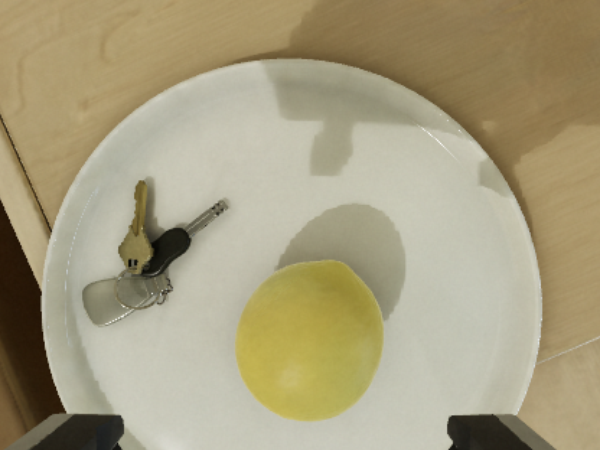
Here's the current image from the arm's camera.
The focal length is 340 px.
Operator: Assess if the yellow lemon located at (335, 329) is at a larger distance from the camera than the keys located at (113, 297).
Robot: no
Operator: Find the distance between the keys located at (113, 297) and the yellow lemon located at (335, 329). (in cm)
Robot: 13.5
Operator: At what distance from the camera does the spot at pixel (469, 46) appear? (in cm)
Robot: 20.1
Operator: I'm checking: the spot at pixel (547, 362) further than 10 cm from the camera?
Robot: yes
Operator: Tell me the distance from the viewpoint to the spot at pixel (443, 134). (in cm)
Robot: 18.7
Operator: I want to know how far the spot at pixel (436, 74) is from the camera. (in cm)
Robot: 20.1
